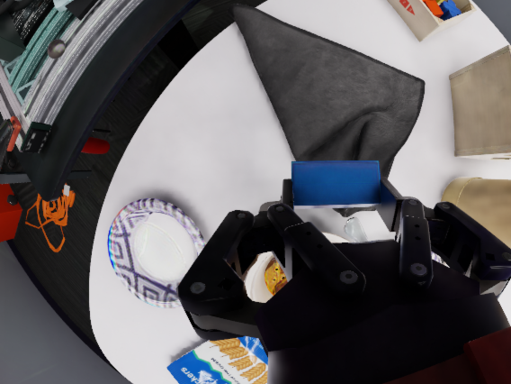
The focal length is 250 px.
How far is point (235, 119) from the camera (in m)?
0.314
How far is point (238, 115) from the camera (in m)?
0.314
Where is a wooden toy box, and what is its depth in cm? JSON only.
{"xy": [500, 116], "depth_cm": 23.2}
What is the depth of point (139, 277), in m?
0.297
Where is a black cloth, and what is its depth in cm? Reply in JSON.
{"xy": [336, 101], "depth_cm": 31.5}
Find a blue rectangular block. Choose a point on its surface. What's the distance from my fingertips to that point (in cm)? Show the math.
Where the fingertips would meet: at (333, 186), depth ≈ 17.2 cm
Blue rectangular block: at (363, 190), depth ≈ 15.5 cm
Ahead = object depth − fingertip depth = 15.5 − 17.2 = -1.7 cm
Right of the fingertips ≈ 1.7 cm
Down from the fingertips ≈ 0.2 cm
Total distance = √(ahead² + right² + down²) = √((-1.7)² + 1.7² + 0.2²) = 2.4 cm
